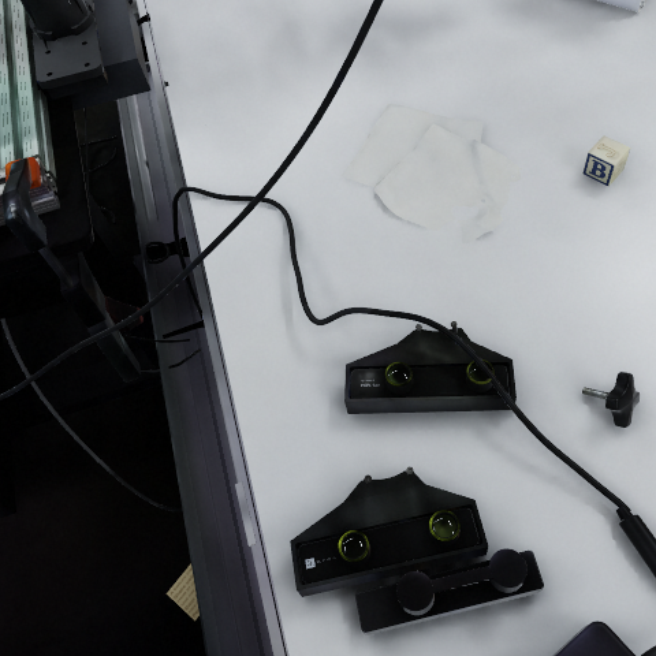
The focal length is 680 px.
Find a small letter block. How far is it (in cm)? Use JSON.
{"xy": [606, 152], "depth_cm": 64.2}
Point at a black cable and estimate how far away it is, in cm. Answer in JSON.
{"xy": [640, 529], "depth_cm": 46.7}
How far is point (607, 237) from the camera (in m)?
0.62
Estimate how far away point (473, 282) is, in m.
0.61
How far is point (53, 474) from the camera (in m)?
1.37
